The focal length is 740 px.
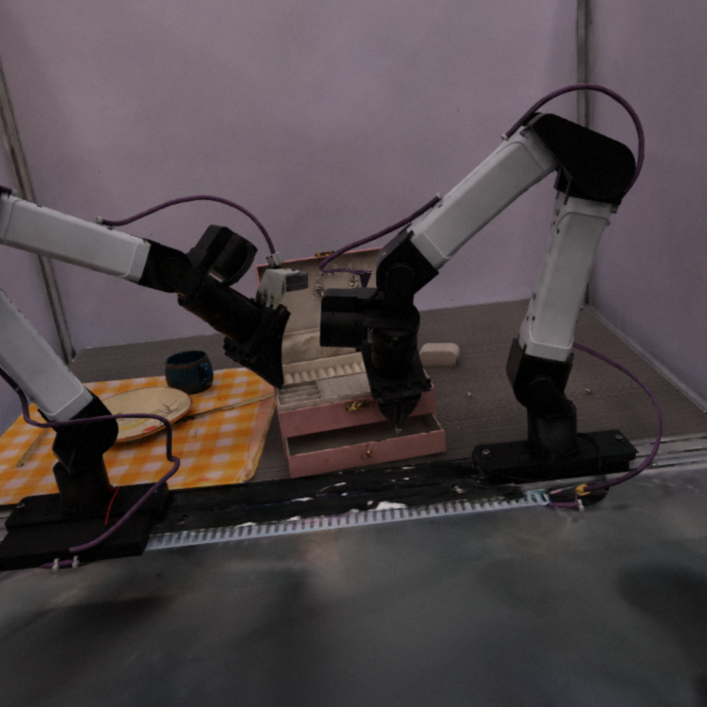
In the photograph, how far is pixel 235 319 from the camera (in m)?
1.01

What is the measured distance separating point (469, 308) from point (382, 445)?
71.7 cm

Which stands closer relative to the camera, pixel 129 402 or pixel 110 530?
pixel 110 530

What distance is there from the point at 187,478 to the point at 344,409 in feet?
0.79

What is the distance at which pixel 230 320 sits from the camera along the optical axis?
100.7 centimetres

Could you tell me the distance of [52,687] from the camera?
698mm

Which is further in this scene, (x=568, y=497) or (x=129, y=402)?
(x=129, y=402)

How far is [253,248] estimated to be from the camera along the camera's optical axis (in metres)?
0.99

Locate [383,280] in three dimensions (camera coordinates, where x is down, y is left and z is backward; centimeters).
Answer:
(-8.6, -3.5, -86.1)

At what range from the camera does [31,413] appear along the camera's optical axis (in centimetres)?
133.7

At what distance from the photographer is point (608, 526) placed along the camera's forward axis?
0.84 meters

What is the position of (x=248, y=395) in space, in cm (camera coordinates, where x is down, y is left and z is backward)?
(7.5, 18.5, -130.4)

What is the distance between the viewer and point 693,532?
0.81 m

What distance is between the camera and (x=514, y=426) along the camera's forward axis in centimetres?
109.4

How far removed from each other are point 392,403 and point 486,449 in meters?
0.14

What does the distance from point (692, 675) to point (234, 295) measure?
2.270ft

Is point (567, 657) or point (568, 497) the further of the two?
point (568, 497)
